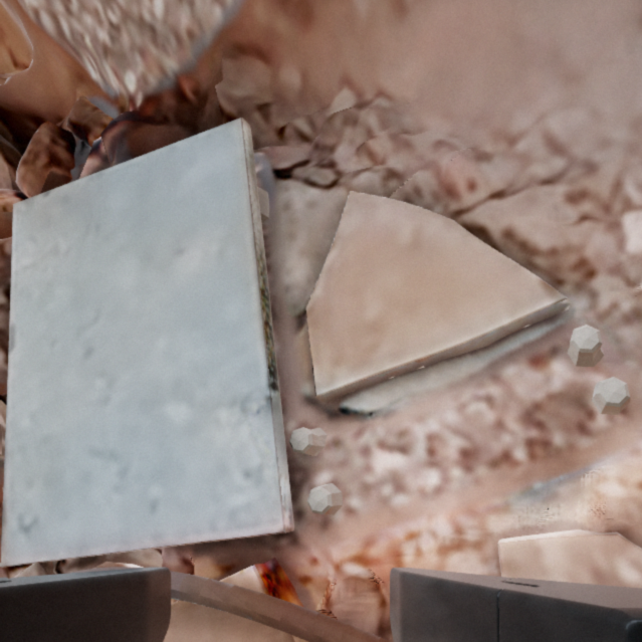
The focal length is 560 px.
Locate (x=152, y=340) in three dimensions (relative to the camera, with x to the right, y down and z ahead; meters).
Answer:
(-0.054, 0.006, 0.178)

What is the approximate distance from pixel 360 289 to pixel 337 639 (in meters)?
0.09

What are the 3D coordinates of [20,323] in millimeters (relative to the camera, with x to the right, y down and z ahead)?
(-110, 1, 204)

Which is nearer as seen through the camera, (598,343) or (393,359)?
(598,343)

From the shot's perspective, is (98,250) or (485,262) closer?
(485,262)

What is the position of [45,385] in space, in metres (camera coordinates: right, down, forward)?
(-0.095, 0.022, 0.192)

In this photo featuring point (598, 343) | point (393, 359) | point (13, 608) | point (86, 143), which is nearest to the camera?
point (13, 608)

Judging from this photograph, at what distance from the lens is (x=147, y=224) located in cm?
19.0

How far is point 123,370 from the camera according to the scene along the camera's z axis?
0.18 m

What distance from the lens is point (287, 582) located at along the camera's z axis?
0.16 metres

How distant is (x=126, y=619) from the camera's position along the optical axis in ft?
0.27

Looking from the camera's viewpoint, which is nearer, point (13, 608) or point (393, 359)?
point (13, 608)

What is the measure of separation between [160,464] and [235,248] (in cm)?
7.0

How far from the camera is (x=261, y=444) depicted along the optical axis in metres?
0.16

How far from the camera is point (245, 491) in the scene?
154mm

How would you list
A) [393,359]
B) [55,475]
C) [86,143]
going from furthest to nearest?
[86,143] → [55,475] → [393,359]

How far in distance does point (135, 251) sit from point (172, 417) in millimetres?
59

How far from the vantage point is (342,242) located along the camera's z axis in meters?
0.17

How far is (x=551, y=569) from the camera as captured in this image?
13.1 centimetres

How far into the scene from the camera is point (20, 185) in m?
0.24

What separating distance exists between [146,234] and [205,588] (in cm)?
11.2

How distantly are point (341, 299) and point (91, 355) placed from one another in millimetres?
87
